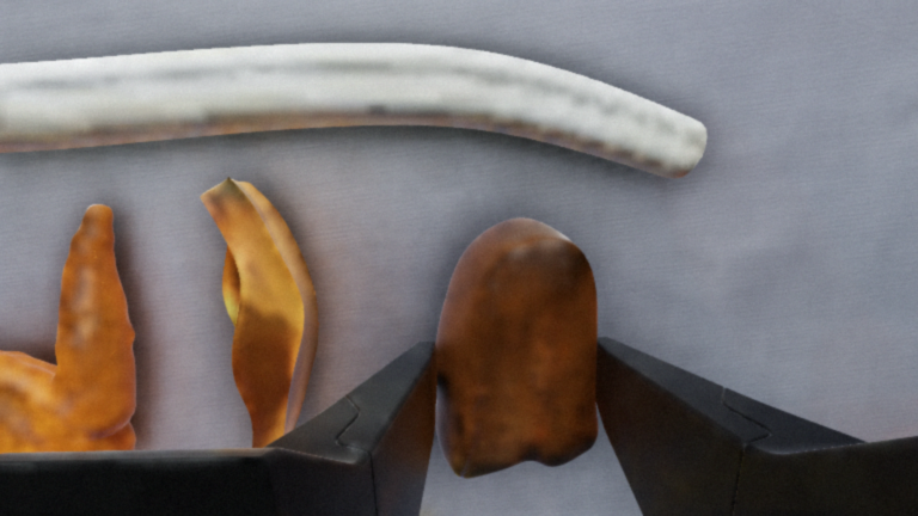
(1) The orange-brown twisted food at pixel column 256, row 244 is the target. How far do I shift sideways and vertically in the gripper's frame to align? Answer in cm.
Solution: It's 6.0cm left and 2.8cm up in the gripper's frame.
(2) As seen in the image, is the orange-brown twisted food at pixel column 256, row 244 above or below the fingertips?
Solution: In the image, the orange-brown twisted food at pixel column 256, row 244 is above the fingertips.
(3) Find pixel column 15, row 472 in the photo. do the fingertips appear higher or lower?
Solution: The fingertips are higher in the photo.
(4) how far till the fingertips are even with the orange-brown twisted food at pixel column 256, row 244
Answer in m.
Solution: About 0.005m.
